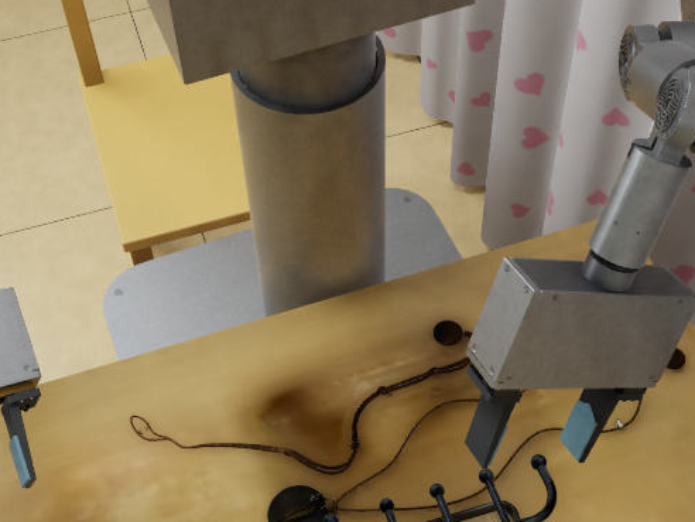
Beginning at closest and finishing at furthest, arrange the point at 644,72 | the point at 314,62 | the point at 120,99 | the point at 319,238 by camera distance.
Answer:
the point at 644,72 → the point at 314,62 → the point at 319,238 → the point at 120,99

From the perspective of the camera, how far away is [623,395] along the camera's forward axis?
2.810 ft

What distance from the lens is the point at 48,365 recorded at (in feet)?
7.06

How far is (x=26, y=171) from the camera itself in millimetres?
2455

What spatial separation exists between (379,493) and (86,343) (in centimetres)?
115.8

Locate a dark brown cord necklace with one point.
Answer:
[383,389]

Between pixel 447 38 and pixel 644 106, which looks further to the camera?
pixel 447 38

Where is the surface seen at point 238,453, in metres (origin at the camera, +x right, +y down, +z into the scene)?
(-0.114, 0.200, 1.184)

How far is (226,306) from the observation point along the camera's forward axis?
1703 mm

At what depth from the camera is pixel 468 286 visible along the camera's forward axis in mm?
1308

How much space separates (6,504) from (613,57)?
0.98 m

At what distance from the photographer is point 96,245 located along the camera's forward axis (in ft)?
7.63

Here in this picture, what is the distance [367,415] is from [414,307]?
14.9 centimetres

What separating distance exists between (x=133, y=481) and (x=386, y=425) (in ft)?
0.88

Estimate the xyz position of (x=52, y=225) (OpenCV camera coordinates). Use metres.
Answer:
(-0.607, -0.073, 2.361)

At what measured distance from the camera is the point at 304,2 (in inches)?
38.25

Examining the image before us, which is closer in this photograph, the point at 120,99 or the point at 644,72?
the point at 644,72

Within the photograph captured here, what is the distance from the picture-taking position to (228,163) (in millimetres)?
1857
